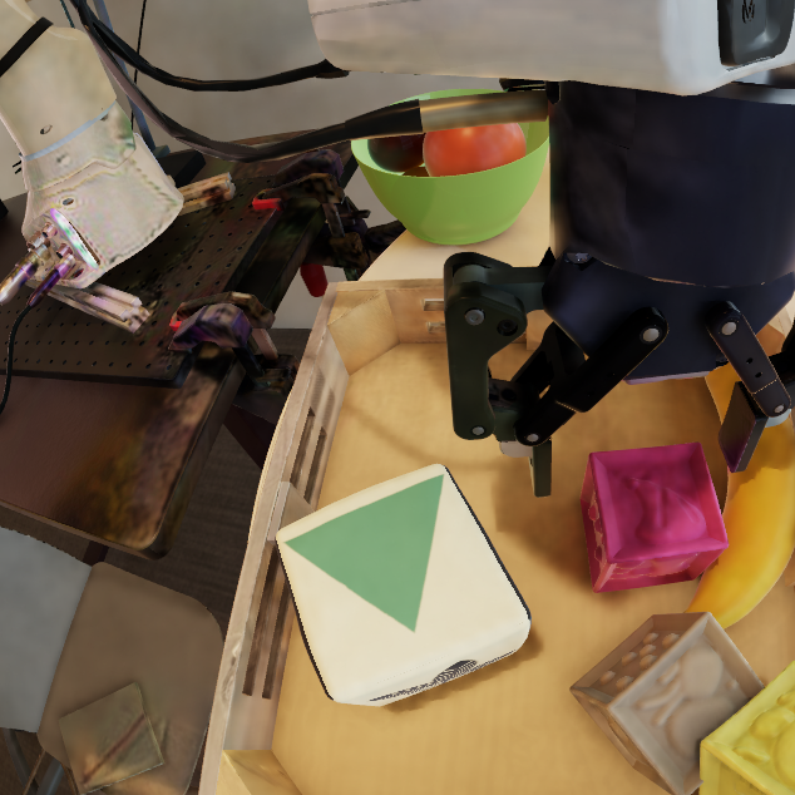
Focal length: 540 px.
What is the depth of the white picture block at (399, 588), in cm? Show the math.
True size ≈ 7.7 cm
Opposite edges: (299, 631), (494, 548)
Apparent size = √((494 − 299)² + (631 − 548)²) = 212 px
Distance from the camera = focal length × true size / apparent size = 540 × 7.7 / 212 = 19.6 cm
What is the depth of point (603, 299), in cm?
14.5
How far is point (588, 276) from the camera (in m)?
0.139
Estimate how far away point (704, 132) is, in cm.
8.5
